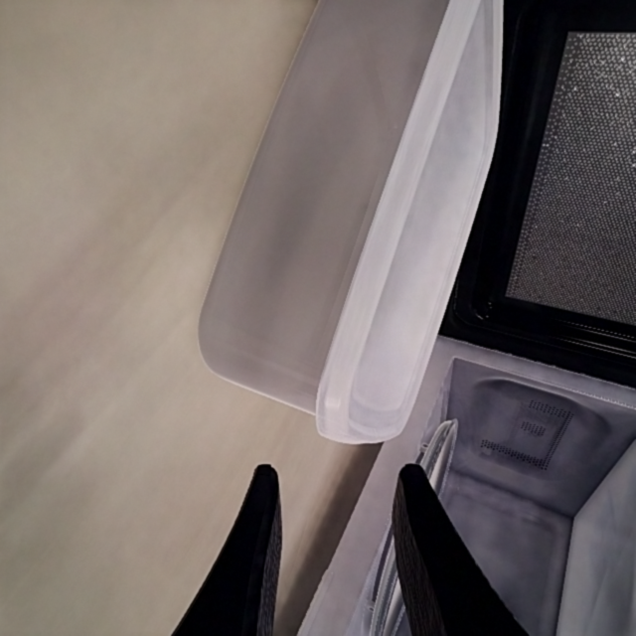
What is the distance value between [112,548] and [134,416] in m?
0.05

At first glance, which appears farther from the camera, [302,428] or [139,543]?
[302,428]

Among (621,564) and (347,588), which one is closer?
(347,588)

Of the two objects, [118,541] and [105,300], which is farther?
[118,541]

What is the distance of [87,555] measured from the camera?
151 mm

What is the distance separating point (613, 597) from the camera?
0.37 meters

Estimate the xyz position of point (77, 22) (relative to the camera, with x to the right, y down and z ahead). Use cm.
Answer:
(-5.5, -6.7, 10.4)

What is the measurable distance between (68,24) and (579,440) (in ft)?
1.75

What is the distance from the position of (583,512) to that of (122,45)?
639 millimetres

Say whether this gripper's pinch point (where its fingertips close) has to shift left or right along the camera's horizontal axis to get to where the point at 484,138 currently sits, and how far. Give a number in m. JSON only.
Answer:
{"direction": "right", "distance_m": 0.086}

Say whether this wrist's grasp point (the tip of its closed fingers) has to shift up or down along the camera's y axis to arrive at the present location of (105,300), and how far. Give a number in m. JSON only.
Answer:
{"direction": "up", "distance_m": 0.050}

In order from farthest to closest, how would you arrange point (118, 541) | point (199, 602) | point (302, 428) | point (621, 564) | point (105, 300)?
1. point (621, 564)
2. point (302, 428)
3. point (118, 541)
4. point (105, 300)
5. point (199, 602)

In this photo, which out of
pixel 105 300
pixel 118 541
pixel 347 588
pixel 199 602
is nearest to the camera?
pixel 199 602

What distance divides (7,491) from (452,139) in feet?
0.62

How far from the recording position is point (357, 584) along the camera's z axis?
341 mm

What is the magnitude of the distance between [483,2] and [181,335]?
167 millimetres

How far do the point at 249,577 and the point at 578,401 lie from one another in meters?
0.44

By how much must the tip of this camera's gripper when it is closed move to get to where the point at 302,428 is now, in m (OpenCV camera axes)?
(-0.015, 0.026, 0.173)

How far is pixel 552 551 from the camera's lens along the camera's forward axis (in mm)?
568

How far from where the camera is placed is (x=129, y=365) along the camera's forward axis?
14.5 centimetres

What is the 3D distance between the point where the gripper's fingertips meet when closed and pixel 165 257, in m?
0.09

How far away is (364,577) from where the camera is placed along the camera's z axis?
1.127 feet

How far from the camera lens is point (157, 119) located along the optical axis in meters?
0.13

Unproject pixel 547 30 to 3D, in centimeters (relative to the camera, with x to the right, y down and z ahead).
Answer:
(13.0, -16.4, 26.1)

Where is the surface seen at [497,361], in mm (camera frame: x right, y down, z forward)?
(178, 43, 455)

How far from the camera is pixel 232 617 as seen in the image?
0.262 ft

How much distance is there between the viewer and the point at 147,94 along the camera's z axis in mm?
125
